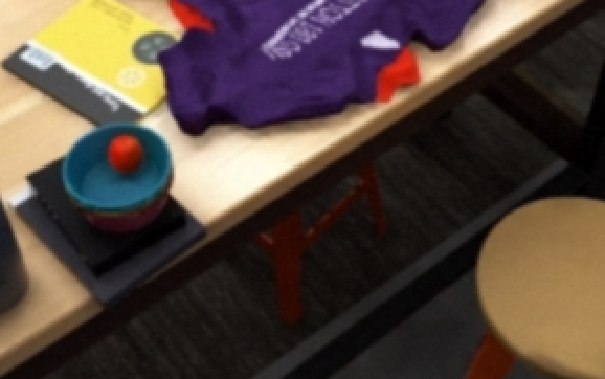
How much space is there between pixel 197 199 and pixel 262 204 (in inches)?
3.37

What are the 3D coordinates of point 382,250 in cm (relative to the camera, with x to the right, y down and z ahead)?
(19.0, 14.3, 243.2)

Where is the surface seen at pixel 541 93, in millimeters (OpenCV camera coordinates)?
(533, -215, 2247)

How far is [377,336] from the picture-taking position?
6.243 feet

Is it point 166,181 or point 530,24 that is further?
point 530,24

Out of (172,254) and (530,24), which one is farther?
(530,24)

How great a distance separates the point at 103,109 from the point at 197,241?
0.819 feet

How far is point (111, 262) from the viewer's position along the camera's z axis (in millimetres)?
1179

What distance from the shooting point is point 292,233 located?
2.117 meters

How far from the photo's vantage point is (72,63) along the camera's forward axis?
1.403 meters

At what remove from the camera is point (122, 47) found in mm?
1422

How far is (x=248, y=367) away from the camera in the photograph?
225.9 cm

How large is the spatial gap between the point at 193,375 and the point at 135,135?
1146mm

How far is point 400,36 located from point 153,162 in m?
0.412

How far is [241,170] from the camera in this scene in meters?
1.299

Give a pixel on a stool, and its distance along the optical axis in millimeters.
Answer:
(285, 248), 2138 millimeters

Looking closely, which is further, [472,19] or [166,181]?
[472,19]

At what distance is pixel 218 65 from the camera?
1.358 metres
